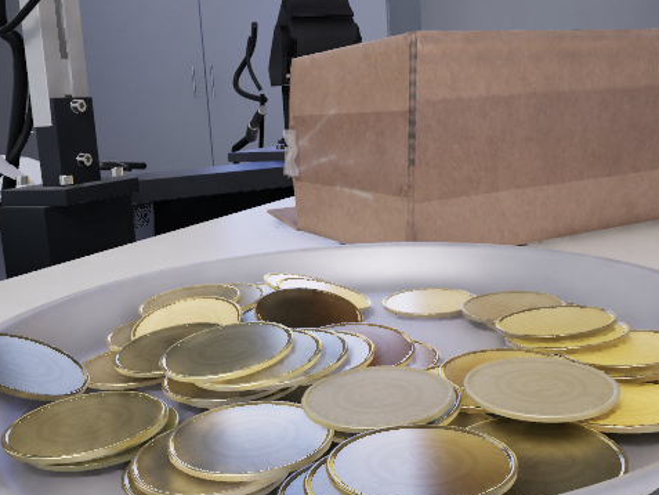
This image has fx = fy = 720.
Estimate depth: the brown cardboard box located at (x=394, y=133). (Unit: inches) approximately 12.9 inches
Estimate the distance between the camera and the gold coin located at (x=281, y=434). (Unit: inches) approximately 5.9 inches
How long would a straight line from the spot at pixel (x=68, y=181) to the brown cardboard box located at (x=394, y=133) be, in inches? approximately 10.5 inches
Say the depth of the spot at pixel (x=78, y=136). (Unit: inches) approximately 20.3 inches
